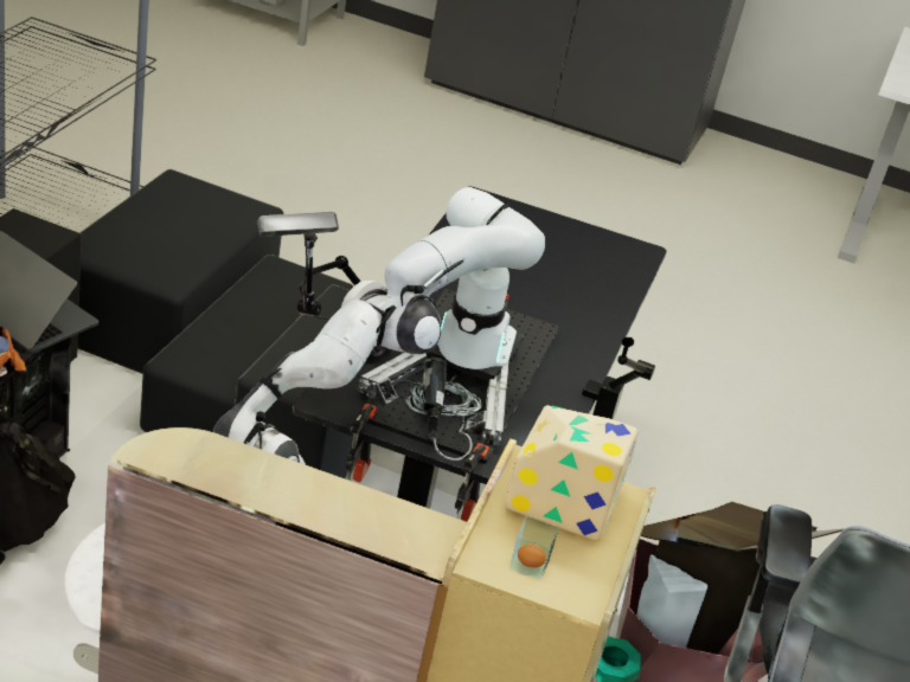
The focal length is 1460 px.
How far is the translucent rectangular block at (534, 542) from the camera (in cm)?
243.3
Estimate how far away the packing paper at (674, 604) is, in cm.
344.0
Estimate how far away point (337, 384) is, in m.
2.944
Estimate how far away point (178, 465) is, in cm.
253.9
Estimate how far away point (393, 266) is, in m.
3.020
